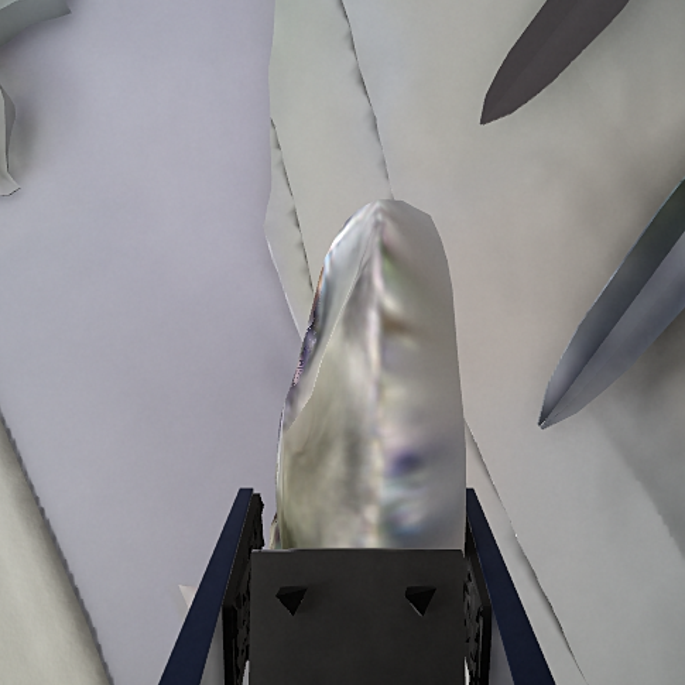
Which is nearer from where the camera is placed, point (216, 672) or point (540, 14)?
point (216, 672)

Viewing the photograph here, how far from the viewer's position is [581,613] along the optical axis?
0.318 meters

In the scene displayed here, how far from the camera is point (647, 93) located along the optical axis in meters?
0.317

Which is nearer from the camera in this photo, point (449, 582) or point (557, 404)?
point (449, 582)

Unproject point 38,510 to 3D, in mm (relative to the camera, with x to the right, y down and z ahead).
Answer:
(-172, 95, 455)

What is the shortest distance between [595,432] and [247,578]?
7.19 inches

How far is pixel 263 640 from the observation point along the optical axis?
0.329 ft

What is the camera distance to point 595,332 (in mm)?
292

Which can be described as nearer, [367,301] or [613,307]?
[367,301]

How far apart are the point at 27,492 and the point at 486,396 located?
27.5cm

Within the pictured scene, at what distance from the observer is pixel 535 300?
0.329 metres

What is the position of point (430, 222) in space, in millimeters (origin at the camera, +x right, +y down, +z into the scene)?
(23, -31, 202)

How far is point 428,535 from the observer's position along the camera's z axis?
17.6 centimetres

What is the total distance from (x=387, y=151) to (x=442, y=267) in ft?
0.679

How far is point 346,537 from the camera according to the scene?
17.5 cm

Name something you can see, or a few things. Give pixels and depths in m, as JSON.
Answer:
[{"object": "yellow handled scissors", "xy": [551, 33], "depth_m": 0.303}, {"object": "black handled scissors", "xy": [670, 274], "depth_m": 0.294}]

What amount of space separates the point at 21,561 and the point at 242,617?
1.026 feet

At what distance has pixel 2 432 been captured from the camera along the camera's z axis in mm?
467
